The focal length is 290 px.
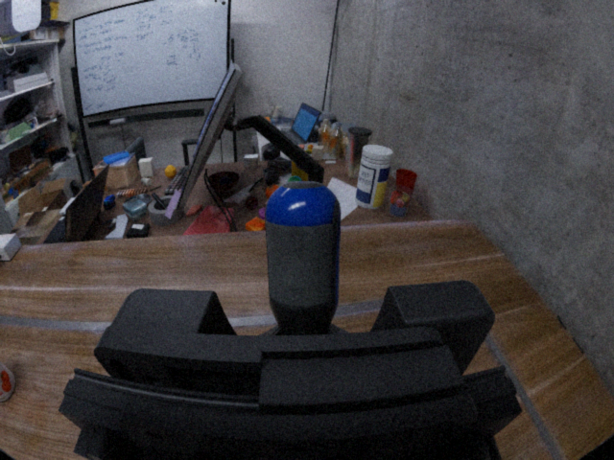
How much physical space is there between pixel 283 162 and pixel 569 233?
108.9 cm

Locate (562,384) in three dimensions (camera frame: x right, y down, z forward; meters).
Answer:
(0.457, 0.277, 0.325)

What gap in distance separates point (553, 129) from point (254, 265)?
720 millimetres

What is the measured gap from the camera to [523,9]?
42.9 cm

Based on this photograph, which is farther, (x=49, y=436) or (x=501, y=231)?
(x=501, y=231)

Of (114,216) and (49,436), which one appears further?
(114,216)

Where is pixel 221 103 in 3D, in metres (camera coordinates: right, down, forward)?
(-0.189, -0.277, 0.581)

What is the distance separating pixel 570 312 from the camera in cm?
42.5

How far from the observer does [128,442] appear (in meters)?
0.034

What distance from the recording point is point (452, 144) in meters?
0.843

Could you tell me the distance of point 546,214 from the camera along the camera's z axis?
0.504 m

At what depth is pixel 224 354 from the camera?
0.039 metres

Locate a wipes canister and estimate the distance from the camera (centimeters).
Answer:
[366, 193], 99.3 centimeters

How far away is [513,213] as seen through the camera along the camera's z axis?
0.609 metres

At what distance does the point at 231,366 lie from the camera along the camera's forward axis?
38 millimetres

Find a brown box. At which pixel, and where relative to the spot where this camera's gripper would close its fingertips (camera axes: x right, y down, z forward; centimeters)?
[126, 173], offset (-77.1, -29.6, 90.8)

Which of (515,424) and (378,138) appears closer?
(515,424)

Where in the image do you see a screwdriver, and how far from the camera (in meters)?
[311,261], 0.118 meters

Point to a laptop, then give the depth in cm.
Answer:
(80, 220), 69.9 cm

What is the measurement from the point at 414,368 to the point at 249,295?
0.495 metres

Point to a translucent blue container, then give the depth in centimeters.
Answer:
(134, 212), 86.3 centimeters

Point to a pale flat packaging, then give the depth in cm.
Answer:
(119, 233), 80.9 cm

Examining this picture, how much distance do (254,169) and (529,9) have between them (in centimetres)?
118.3
